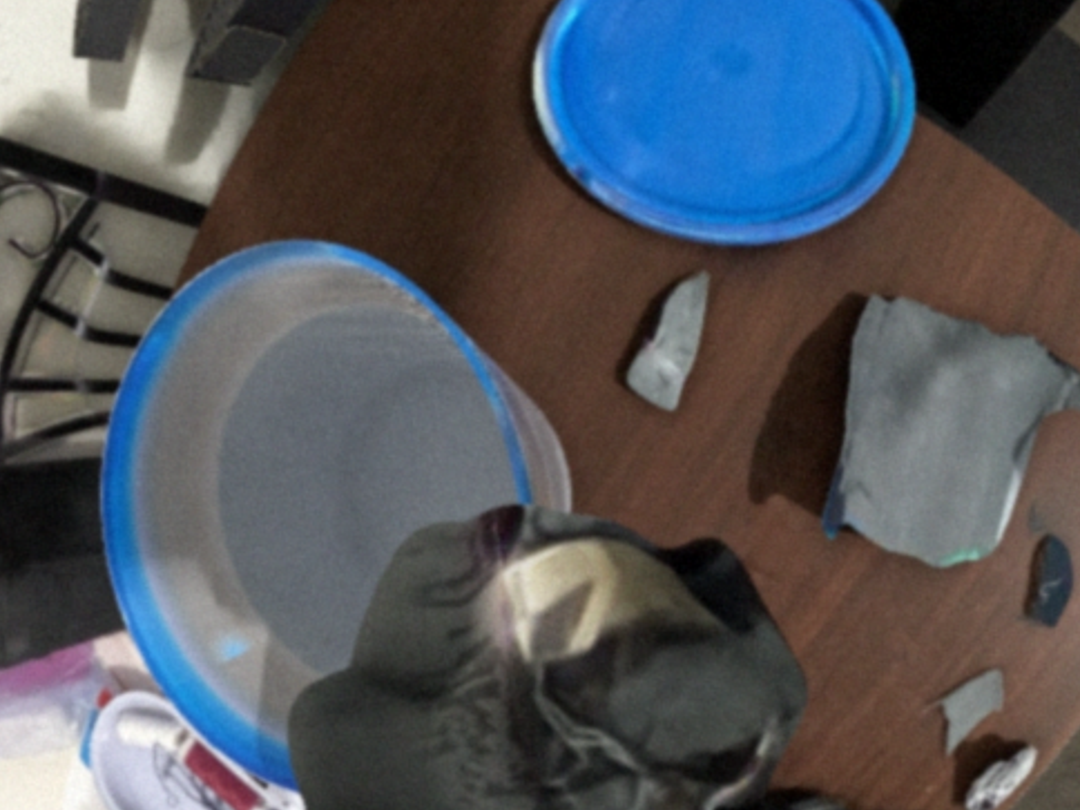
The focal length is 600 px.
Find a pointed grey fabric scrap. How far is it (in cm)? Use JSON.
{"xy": [672, 322], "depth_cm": 26.1}
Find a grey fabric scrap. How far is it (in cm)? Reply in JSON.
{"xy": [904, 445], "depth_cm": 22.9}
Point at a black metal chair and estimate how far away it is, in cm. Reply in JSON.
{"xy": [30, 159], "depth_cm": 20.6}
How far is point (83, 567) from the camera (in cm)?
25.1
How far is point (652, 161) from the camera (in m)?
0.257
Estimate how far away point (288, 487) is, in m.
0.271
